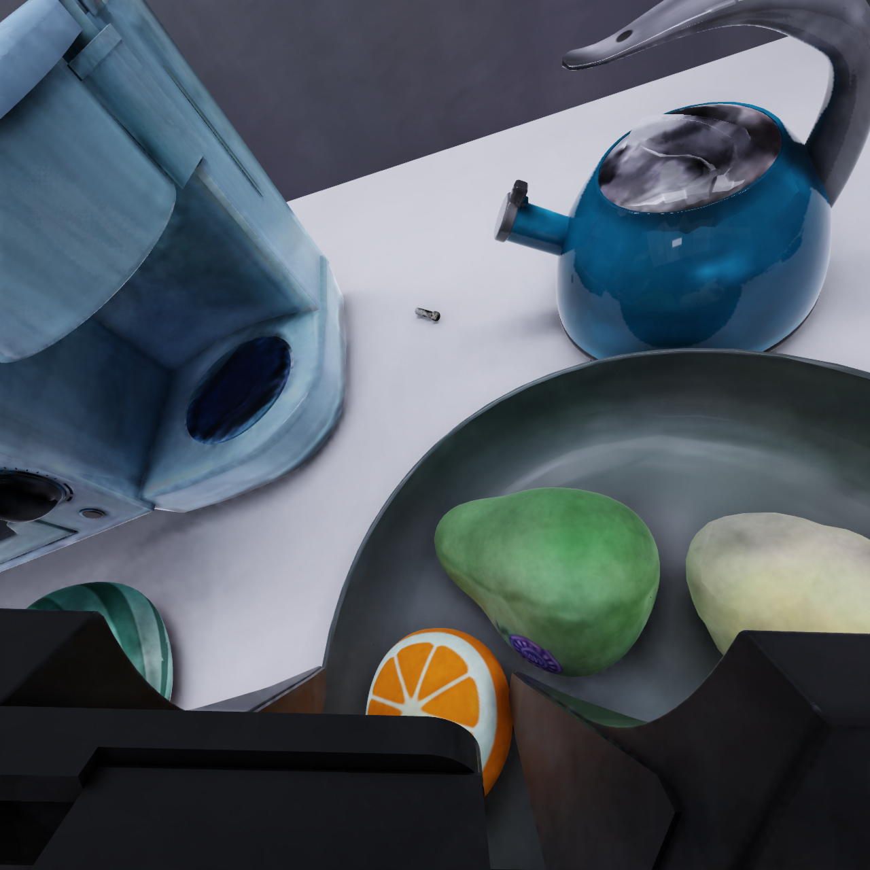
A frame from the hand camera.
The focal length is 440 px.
### Checking alignment with the point at [103, 238]: does the arm go left or right?
left

### Left of the end effector or right of it, where's the point at [644, 35]?
right

### Along the approach axis, how far is the point at [103, 238] ahead of the jaws? In millimeters, please. Leave out the unit.
72

### For alignment with the point at [431, 339], how should the TCP move sideways and vertically in the tool frame? In millimeters, please.
right by 4 and up by 79

### Tell me how far into the scene the point at [431, 339] sits, measured from the camera. In millimeters, please. Leave out the unit.
297

### What forward advance puts the fingertips level with the point at [644, 35]? In millimeters, please. Leave out the unit.
78

### How far is the point at [644, 35] from the tool's pointing line, up or down, in the wrist camera image? In millimeters, please.
up by 198

